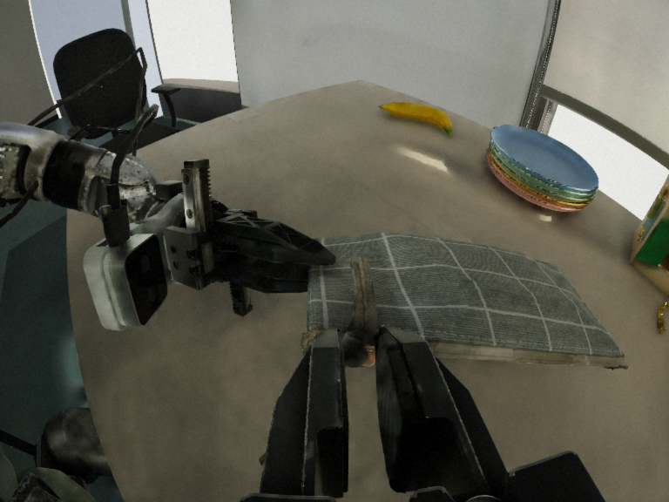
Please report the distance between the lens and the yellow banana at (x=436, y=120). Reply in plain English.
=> The scene depth at the yellow banana at (x=436, y=120) is 55.7 cm.
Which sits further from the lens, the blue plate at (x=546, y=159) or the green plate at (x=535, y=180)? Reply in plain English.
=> Between the blue plate at (x=546, y=159) and the green plate at (x=535, y=180), the one that lies farther from the camera is the blue plate.
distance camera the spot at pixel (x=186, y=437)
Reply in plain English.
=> The distance between the lens and the spot at pixel (x=186, y=437) is 18.9 cm.
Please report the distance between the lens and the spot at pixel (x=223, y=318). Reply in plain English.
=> Along the camera's viewing axis, the spot at pixel (x=223, y=318) is 26.7 cm out.
